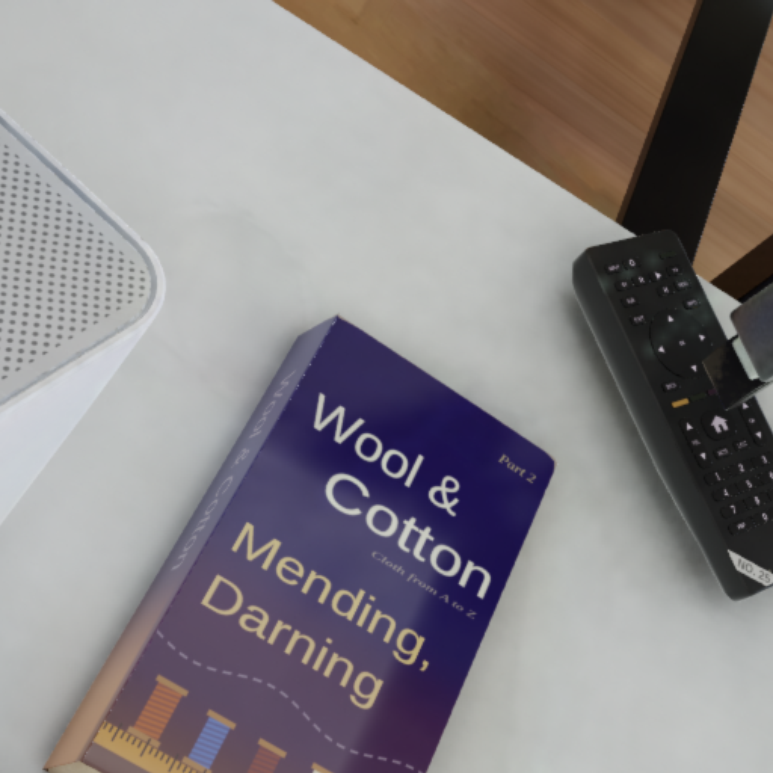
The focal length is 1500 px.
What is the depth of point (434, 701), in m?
0.519
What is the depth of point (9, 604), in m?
0.487
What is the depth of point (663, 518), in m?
0.641
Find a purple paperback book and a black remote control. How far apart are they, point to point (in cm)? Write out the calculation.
Purple paperback book: at (316, 628), depth ≈ 50.7 cm
Black remote control: at (746, 470), depth ≈ 63.3 cm
Offset in the image plane ≈ 17.0 cm
Depth offset = 63.3 - 50.7 = 12.6 cm
Straight-line distance = √(offset in the image plane² + depth offset²) = √(17.0² + 12.6²) = 21.2 cm
